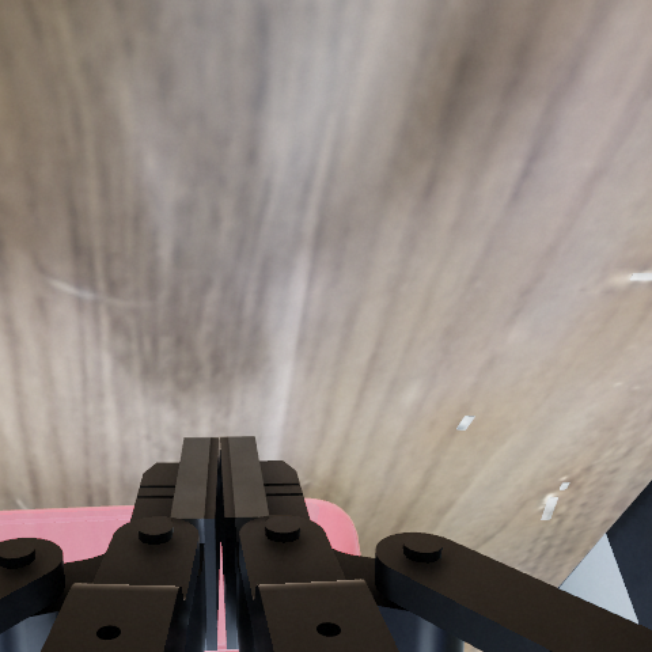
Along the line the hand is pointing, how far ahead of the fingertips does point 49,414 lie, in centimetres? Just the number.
2.7
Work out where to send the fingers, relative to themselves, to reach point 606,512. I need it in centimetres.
10.4 to the right / 3.3 down / 6.2 forward
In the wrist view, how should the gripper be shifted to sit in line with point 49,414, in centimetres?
3.7 to the left / 0.7 up
